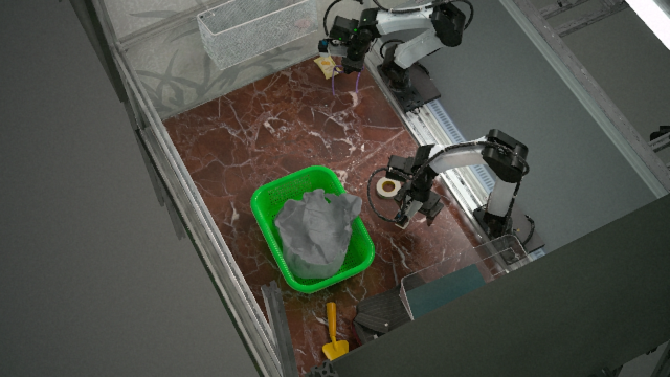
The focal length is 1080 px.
Tell me how wide the gray crumpled cloth at (312, 224) is. Use meters. -> Around 0.24 meters across.
What distance separates the white wire mesh basket at (210, 47) from the camera, in meters? -> Maybe 3.24 meters.
